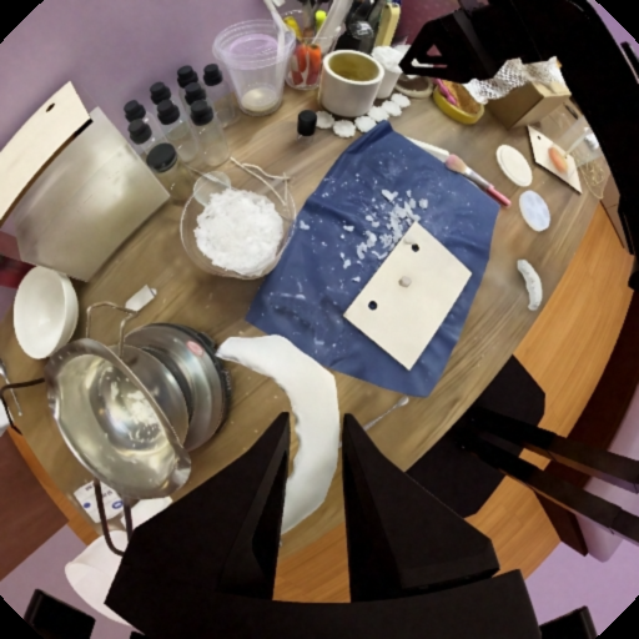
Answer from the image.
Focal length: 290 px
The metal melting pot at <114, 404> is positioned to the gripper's left.
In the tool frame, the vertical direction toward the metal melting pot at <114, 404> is down.
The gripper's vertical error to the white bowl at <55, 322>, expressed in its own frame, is 1.3 inches down.
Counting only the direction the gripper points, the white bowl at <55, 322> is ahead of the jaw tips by 6.3 inches.
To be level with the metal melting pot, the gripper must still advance 3.0 inches.
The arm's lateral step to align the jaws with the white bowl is 13.8 inches to the left.
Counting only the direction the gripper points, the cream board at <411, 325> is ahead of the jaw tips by 8.3 inches.
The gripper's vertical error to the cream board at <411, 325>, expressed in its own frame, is 2.2 inches down.
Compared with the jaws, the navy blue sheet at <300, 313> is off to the left.
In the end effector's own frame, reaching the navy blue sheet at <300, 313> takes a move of 0.9 inches to the left, 1.6 inches down and 8.1 inches forward.
